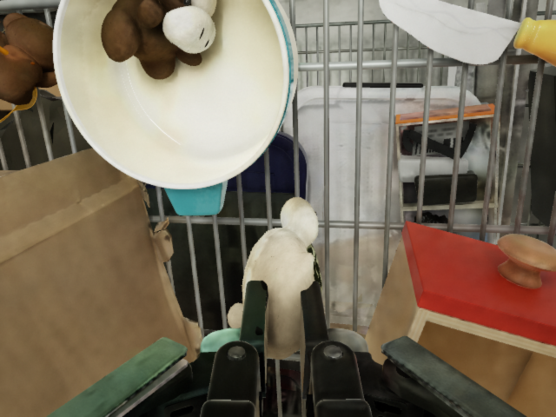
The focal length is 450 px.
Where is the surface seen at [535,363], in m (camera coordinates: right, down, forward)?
(0.168, 0.101, 0.295)

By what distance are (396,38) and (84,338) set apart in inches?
9.94

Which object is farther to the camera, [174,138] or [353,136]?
[353,136]

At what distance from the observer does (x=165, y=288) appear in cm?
33.6

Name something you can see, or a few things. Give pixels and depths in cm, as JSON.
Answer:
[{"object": "toy knife", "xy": [432, 23], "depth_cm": 24.9}]

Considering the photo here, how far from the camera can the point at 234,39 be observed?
271mm

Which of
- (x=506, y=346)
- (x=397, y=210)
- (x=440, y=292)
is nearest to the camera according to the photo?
(x=440, y=292)

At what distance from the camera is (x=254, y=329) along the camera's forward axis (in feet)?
0.448

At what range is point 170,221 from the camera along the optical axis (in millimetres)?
330

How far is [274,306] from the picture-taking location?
6.23 inches

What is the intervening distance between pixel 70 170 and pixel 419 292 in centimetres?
20.8

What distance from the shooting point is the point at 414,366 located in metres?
0.112

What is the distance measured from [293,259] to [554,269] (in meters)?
0.144

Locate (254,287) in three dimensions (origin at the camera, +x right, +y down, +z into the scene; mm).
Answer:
(-8, 28, 160)

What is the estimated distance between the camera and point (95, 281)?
0.904 ft

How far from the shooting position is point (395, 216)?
0.730 metres

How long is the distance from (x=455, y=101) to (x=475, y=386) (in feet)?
2.037

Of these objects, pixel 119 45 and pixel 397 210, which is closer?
pixel 119 45
